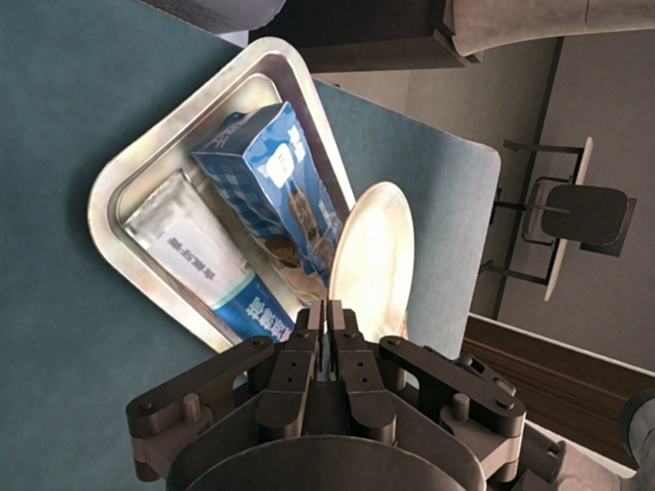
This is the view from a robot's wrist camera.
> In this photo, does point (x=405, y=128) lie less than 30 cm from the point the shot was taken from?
no
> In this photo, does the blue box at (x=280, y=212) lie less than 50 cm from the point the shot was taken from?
yes
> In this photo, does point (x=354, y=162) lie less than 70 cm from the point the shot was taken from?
yes
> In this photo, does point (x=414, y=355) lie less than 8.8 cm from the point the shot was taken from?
no
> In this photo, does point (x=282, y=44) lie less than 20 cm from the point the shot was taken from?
no
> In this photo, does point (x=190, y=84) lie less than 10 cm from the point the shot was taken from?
no
